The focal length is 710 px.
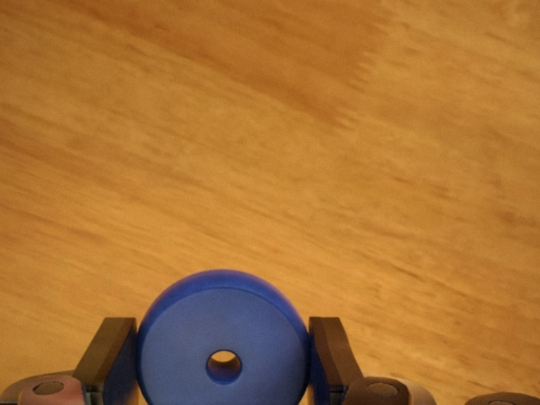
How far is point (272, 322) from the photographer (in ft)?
0.49

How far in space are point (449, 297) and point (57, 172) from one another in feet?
0.45

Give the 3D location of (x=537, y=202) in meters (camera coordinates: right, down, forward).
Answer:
(0.089, 0.000, 0.240)

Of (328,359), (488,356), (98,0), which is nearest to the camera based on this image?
(328,359)

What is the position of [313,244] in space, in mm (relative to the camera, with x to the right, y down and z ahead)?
(15, 14, 239)

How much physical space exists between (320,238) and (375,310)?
0.03 meters

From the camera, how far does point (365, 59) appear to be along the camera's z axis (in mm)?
230

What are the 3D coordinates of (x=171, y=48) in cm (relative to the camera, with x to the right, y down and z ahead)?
(-3.2, -4.9, 22.7)

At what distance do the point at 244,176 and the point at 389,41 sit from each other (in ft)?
0.21

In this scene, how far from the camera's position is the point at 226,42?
227mm

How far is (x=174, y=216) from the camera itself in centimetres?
23.6

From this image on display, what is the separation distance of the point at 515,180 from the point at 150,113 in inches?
4.79

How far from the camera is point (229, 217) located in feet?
0.78

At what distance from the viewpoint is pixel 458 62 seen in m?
0.23

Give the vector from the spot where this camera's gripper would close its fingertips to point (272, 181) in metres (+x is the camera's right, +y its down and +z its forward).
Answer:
(0.011, -0.042, 0.073)

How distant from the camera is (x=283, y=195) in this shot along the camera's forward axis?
0.24 metres

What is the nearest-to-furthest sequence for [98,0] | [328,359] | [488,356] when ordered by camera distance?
1. [328,359]
2. [98,0]
3. [488,356]

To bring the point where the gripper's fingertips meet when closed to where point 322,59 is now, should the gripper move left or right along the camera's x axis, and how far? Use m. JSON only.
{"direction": "right", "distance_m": 0.027}

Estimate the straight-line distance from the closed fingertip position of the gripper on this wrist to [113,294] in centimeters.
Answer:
8.8

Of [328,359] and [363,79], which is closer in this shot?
[328,359]

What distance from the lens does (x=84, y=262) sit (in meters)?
0.24

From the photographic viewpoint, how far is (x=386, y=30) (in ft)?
0.75

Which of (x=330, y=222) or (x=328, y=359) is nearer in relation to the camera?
(x=328, y=359)

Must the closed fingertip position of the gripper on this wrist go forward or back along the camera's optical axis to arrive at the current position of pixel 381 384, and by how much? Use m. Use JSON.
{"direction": "back", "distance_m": 0.045}

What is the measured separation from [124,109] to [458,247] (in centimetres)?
12.0

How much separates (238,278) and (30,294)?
116 millimetres
